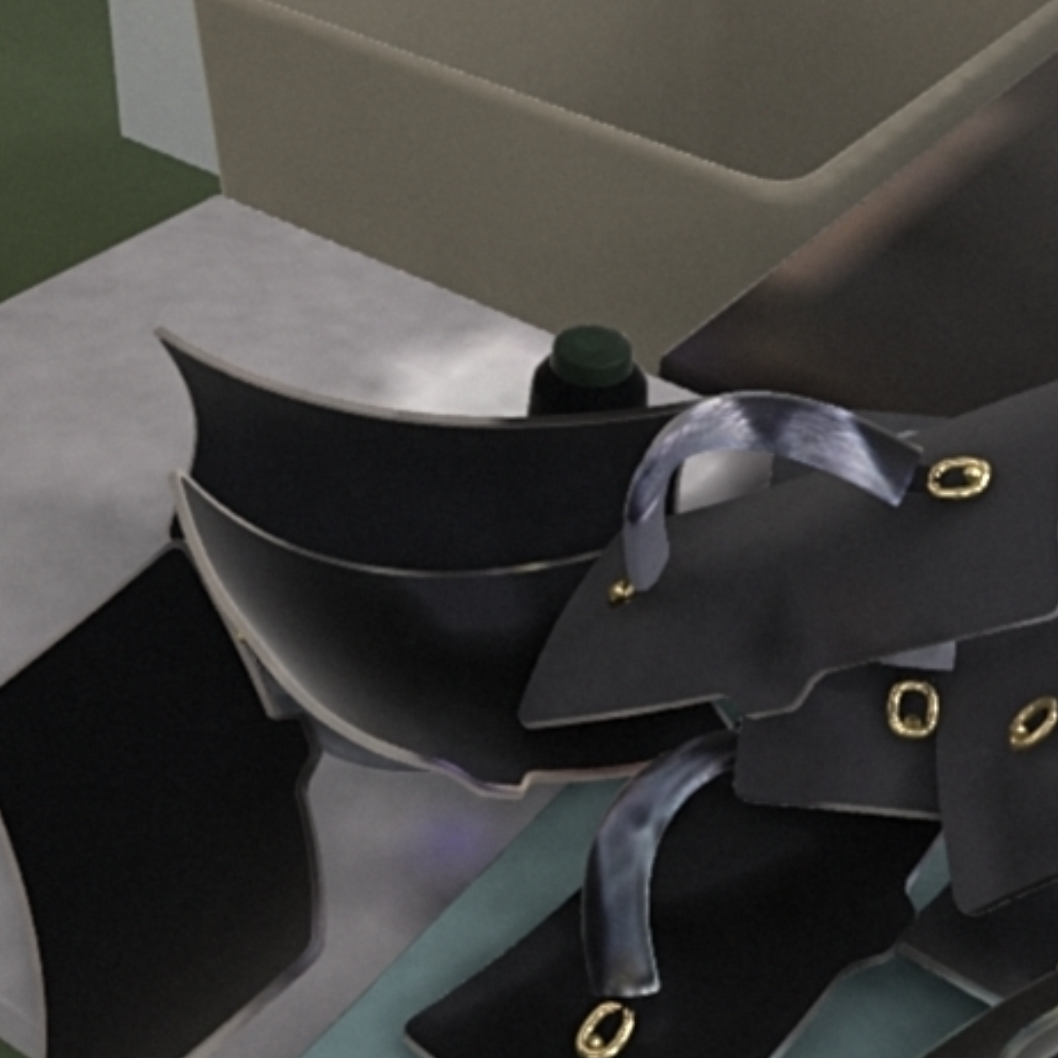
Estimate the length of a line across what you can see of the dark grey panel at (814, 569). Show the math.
Physical size: about 10.1 cm
Edges: (802, 398), (822, 675)
Size in the image = sqrt((822 - 802)^2 + (675 - 398)^2) = 278 px
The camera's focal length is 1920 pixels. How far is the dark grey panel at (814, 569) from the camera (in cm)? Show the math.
Depth = focal length * physical size / size in the image = 1920 * 10.1 / 278 = 69.8 cm
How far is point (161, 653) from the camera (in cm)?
76.3
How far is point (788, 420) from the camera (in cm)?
69.8
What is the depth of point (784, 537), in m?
0.758
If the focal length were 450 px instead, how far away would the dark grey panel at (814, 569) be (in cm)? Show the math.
Depth = focal length * physical size / size in the image = 450 * 10.1 / 278 = 16.3 cm
